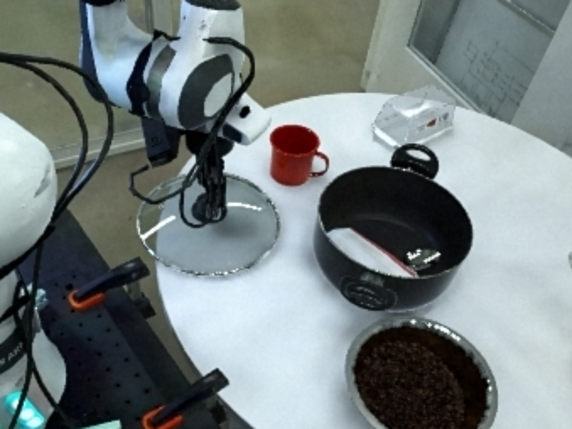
direct distance the black pot located at (387, 218)–the metal bowl located at (476, 377) (inches) = 14
est. distance the red mug located at (294, 168) to the spot at (534, 85) (inches) = 43
depth of the black pot located at (387, 218) (inches) = 43
the red mug located at (294, 168) behind the spot at (336, 252) (depth) (inches) = 8
the spot at (34, 232) distance from lens (inches) = 15
closer to camera (the spot at (480, 176) vs the metal bowl located at (476, 377)) = metal bowl located at (476, 377)
